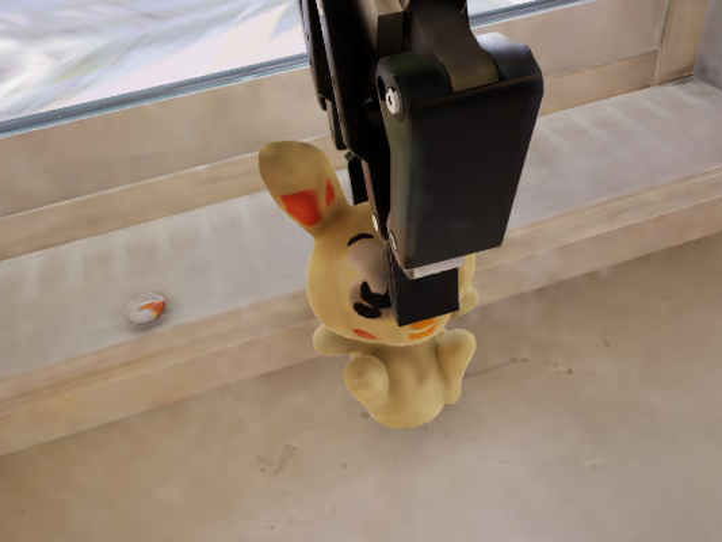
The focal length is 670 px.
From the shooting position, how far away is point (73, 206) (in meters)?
0.317

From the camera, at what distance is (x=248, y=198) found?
337 millimetres

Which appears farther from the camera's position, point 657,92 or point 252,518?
point 657,92

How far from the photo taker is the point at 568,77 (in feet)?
1.174

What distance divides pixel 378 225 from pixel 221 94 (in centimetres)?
15.9

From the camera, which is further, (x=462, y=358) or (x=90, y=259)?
(x=90, y=259)

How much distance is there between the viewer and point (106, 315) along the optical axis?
281 millimetres

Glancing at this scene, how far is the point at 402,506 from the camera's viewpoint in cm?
27.8

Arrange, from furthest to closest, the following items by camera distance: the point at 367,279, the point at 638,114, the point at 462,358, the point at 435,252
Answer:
the point at 638,114 → the point at 462,358 → the point at 367,279 → the point at 435,252

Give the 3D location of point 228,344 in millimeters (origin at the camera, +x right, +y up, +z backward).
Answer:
(-56, -31, -281)

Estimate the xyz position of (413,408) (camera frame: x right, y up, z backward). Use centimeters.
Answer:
(2.0, -5.2, -25.4)

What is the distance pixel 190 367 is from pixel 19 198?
11.1 centimetres

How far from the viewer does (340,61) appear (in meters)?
0.161

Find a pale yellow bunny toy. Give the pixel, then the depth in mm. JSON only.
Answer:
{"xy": [386, 367], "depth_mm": 248}

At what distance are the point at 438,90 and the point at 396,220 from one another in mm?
42

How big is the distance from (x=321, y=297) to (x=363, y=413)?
109mm

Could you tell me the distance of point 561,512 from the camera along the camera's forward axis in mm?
268

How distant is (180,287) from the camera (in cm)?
28.9

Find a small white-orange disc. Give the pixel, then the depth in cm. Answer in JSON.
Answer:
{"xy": [137, 312], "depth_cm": 27.2}
